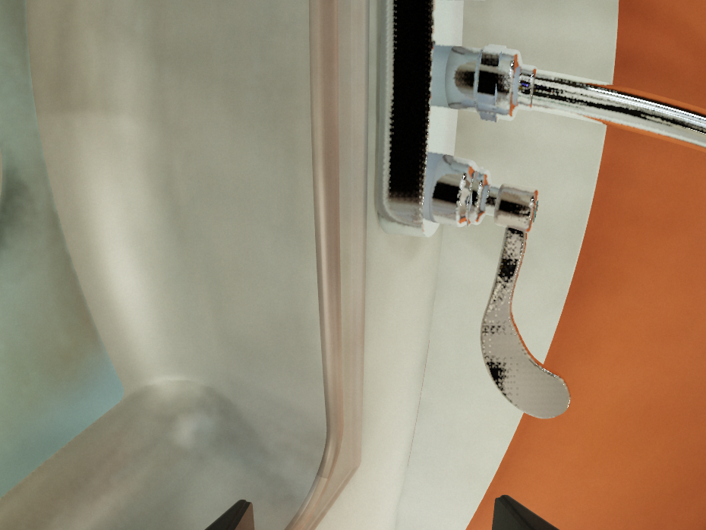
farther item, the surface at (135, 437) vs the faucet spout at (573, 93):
the surface at (135, 437)
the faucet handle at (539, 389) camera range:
176 mm
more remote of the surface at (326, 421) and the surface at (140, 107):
the surface at (326, 421)
